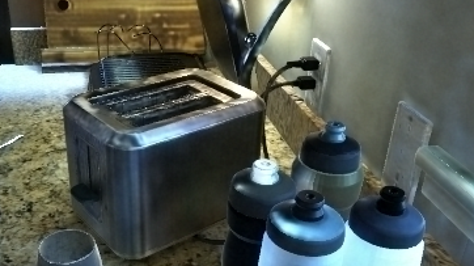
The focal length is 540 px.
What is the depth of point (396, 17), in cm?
70.1
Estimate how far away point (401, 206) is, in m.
0.477
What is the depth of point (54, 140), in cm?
107.4
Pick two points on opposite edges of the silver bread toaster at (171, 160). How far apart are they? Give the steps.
Real size ≈ 28.7 cm
Opposite edges: (69, 185), (261, 140)
Size in the image = √((261 − 69)² + (185 − 140)²) = 197 px
